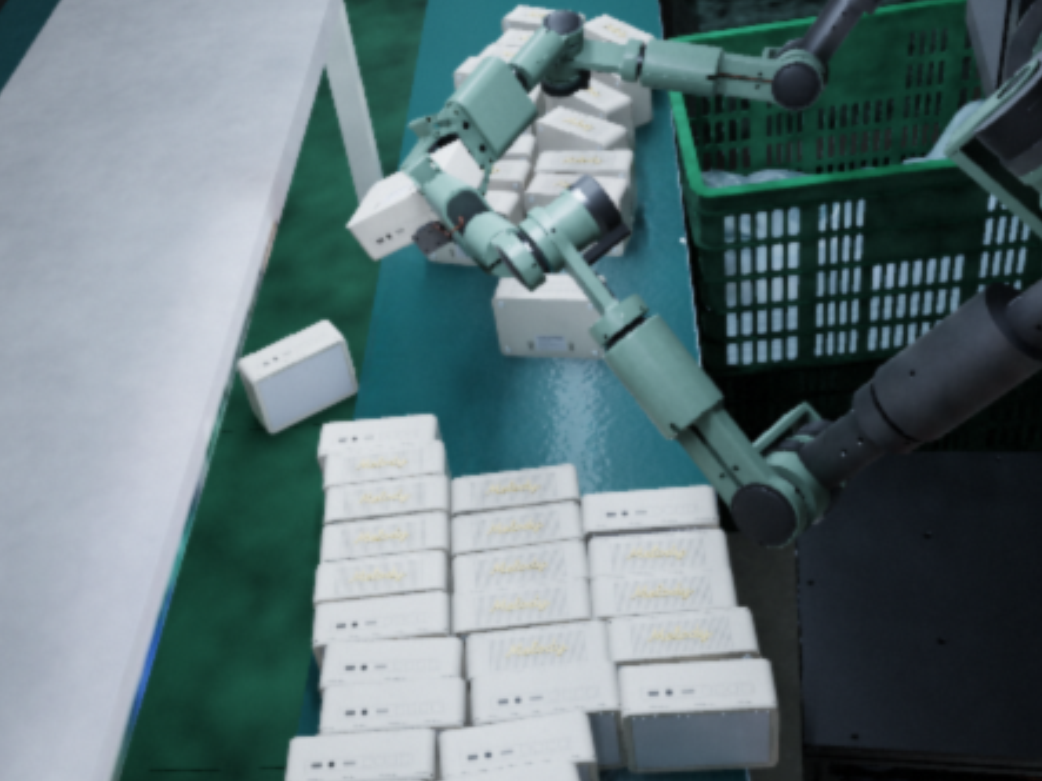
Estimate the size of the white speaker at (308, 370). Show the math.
Physical span: about 14.6 cm
Endpoints: (249, 399), (348, 352)
Span in the image = sqrt((348 - 249)^2 + (399 - 352)^2) = 110 px
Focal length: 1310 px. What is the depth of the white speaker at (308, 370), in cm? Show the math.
Depth = focal length * physical span / span in the image = 1310 * 14.6 / 110 = 173.9 cm
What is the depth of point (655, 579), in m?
1.294
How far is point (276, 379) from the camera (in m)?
1.718
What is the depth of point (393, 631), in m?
1.305
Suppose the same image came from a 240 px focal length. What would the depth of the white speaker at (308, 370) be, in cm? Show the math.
Depth = focal length * physical span / span in the image = 240 * 14.6 / 110 = 31.9 cm
